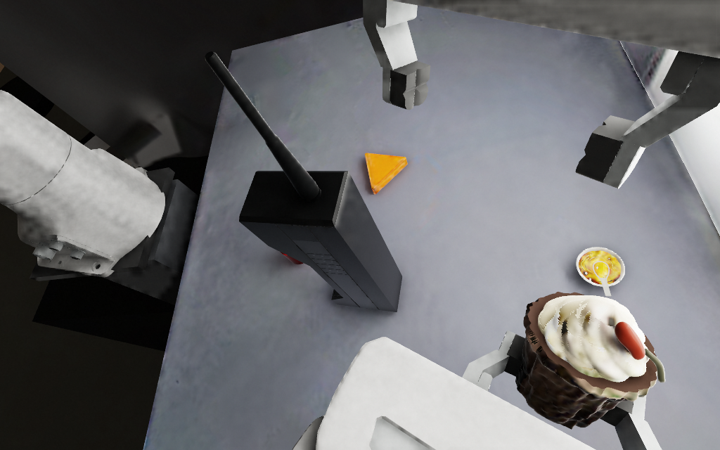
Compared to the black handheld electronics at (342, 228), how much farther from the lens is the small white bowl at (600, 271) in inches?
4.3
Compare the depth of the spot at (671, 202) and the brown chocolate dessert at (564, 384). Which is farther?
spot at (671, 202)
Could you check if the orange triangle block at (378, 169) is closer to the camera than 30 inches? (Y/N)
Y
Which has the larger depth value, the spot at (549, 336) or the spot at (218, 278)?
spot at (218, 278)
